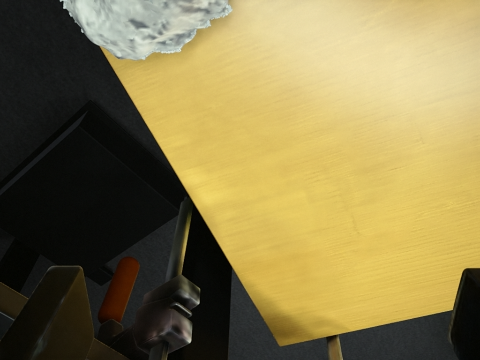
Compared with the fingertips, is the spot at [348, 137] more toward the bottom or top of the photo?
The spot at [348, 137] is nearer the top of the photo than the fingertips.
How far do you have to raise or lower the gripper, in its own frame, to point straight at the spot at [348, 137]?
It's 5.2cm down in the gripper's frame.
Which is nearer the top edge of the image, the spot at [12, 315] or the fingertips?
The fingertips are nearer the top of the image than the spot at [12, 315].
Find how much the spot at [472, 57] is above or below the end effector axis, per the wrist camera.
Around 1.6cm up, I think.
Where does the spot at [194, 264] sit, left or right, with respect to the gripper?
Left!
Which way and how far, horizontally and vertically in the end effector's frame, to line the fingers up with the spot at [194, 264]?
Go 6.4cm left and 25.5cm down.
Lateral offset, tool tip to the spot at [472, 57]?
Maybe 16.6cm right.
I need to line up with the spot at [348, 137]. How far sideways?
Around 8.4cm right.
